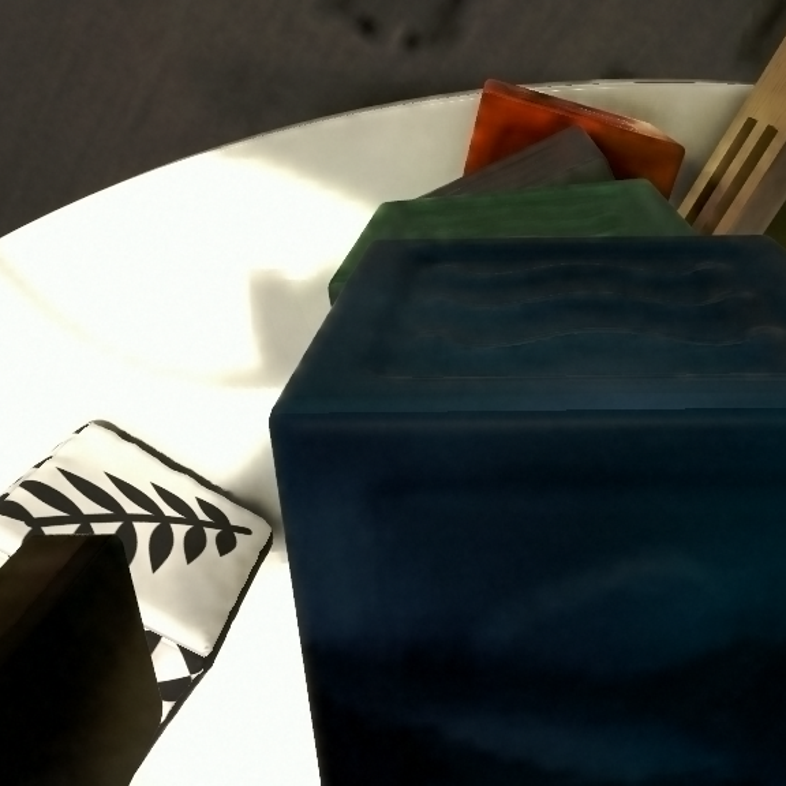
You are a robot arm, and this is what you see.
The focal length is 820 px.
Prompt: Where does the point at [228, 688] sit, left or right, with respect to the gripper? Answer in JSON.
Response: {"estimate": "left"}

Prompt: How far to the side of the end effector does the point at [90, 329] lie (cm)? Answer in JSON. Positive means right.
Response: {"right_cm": -15.2}

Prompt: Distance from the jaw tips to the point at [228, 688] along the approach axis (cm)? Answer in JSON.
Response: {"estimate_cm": 19.3}

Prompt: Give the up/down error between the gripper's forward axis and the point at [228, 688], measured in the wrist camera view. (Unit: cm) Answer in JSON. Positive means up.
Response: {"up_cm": -21.0}

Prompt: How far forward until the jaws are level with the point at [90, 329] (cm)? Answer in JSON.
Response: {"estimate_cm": 19.4}

